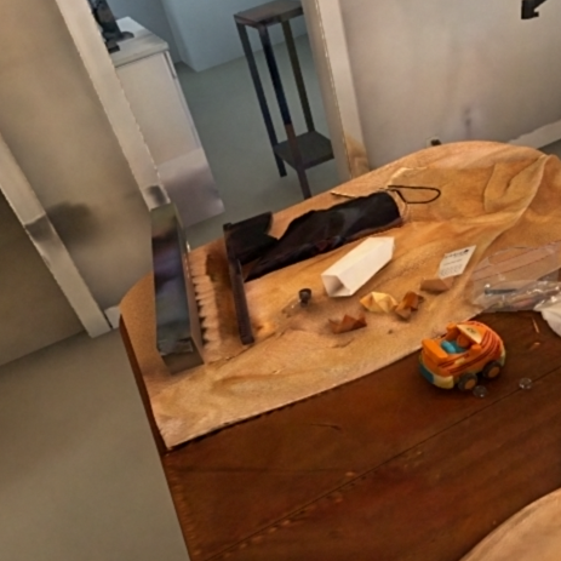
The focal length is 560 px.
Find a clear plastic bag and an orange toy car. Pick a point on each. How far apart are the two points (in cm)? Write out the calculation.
Clear plastic bag: pixel (517, 286), depth ≈ 91.4 cm
Orange toy car: pixel (471, 341), depth ≈ 81.5 cm
Offset in the image plane ≈ 13.3 cm
Depth offset = 91.4 - 81.5 = 9.9 cm
Distance = √(offset in the image plane² + depth offset²) = √(13.3² + 9.9²) = 16.6 cm
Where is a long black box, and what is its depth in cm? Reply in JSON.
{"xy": [182, 356], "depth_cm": 97.1}
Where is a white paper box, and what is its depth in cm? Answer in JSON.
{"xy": [367, 256], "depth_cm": 102.3}
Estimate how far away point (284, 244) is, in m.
1.169
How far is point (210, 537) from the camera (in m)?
0.730
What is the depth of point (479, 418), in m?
0.774
